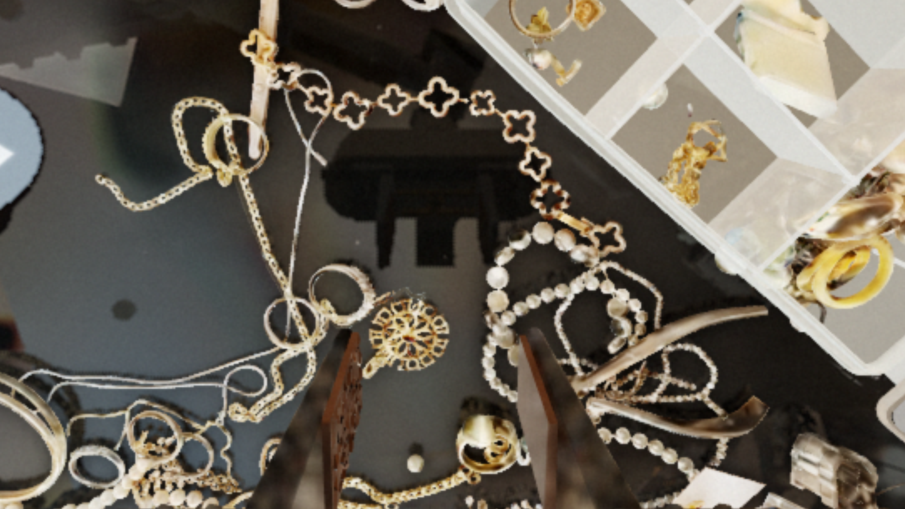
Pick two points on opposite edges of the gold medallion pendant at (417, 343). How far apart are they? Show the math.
Physical size ~ 1.9 cm
Opposite edges: (402, 333), (438, 357)
Size in the image = sqrt((438 - 402)**2 + (357 - 333)**2) = 43 px
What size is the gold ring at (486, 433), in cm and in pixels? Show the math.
Physical size ~ 2.7 cm
Opposite edges: (455, 448), (518, 448)
Size in the image = 518 - 455 = 63 px
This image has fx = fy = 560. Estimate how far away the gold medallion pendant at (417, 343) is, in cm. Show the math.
Distance = focal length * physical size / size in the image = 560 * 1.9 / 43 = 24.7 cm
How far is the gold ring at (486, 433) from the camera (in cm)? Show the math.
Distance = focal length * physical size / size in the image = 560 * 2.7 / 63 = 24.0 cm
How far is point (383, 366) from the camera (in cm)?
23.6
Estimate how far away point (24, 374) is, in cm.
23.9
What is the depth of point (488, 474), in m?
0.253
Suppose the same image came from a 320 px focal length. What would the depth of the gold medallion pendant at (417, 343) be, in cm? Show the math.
Distance = focal length * physical size / size in the image = 320 * 1.9 / 43 = 14.1 cm
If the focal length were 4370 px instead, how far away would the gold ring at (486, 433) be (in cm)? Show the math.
Distance = focal length * physical size / size in the image = 4370 * 2.7 / 63 = 187.3 cm
